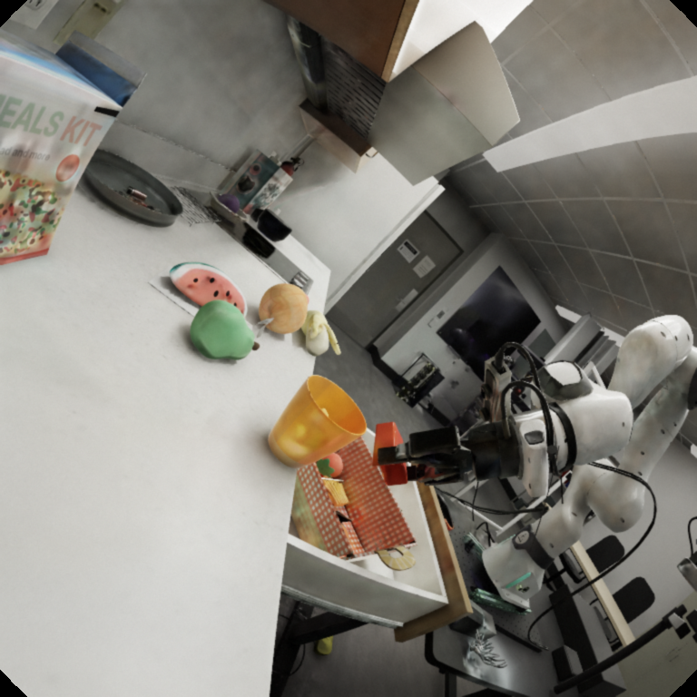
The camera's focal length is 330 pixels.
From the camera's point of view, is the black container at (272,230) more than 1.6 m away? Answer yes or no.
No.

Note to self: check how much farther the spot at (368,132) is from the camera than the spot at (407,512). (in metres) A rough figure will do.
~0.42 m.

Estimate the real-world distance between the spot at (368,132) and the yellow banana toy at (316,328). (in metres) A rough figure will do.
~0.91 m.

